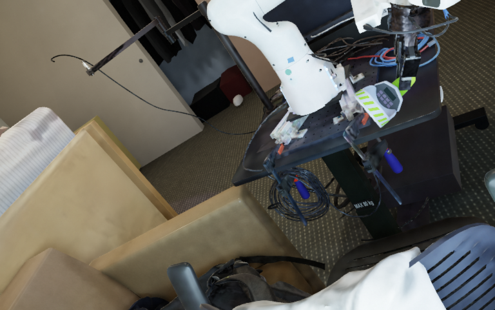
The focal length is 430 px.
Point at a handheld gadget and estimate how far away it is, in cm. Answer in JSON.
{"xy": [385, 104], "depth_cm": 89.6}
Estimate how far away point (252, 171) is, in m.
1.228
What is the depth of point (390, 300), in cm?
42.7
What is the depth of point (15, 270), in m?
1.382
